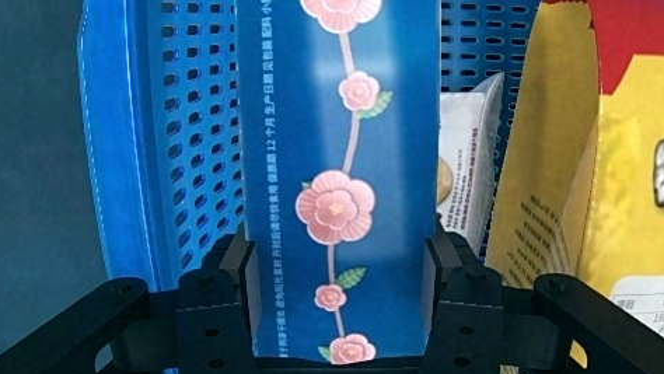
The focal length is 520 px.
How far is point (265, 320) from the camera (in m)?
0.14
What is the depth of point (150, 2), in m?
0.13
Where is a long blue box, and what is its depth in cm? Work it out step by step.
Location: (356, 115)
Endpoints: (238, 120), (439, 120)
Apparent size = 439 − 238 = 201 px
Physical size ≈ 5.0 cm
Depth = focal length × physical size ÷ apparent size = 520 × 5.0 ÷ 201 = 12.9 cm
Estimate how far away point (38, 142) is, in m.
0.24
